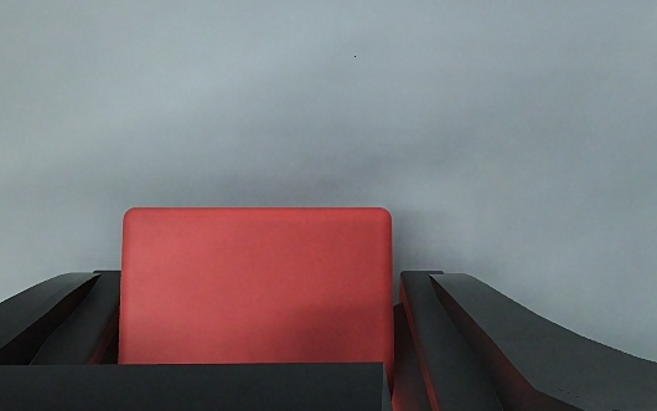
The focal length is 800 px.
<question>depth of the spot at pixel (572,139)
Roughly is fine.</question>
<answer>Approximately 0.15m</answer>
<question>How far would I have to move to get from the spot at pixel (511,210) to the spot at pixel (491,304) in a straight line? Roughly is fine.</question>
<answer>Approximately 0.05m</answer>
<question>Please tell me the depth of the spot at pixel (511,210) as seen from the camera. Roughly is fine.</question>
<answer>Approximately 0.15m</answer>
<question>Give me the depth of the spot at pixel (491,304). Roughly is fine.</question>
<answer>Approximately 0.10m</answer>
<question>Distance of the spot at pixel (277,20) from the lens? Roughly is fine.</question>
<answer>Approximately 0.15m</answer>
<question>Which is nearer to us in this shot, the spot at pixel (154,150) or the spot at pixel (181,261)?</question>
<answer>The spot at pixel (181,261)</answer>
<question>Say the depth of the spot at pixel (480,103). Roughly is fine.</question>
<answer>Approximately 0.15m</answer>
<question>What is the direct line distance between the spot at pixel (277,20) and the spot at pixel (480,103)? Roughly is fine.</question>
<answer>Approximately 0.04m</answer>
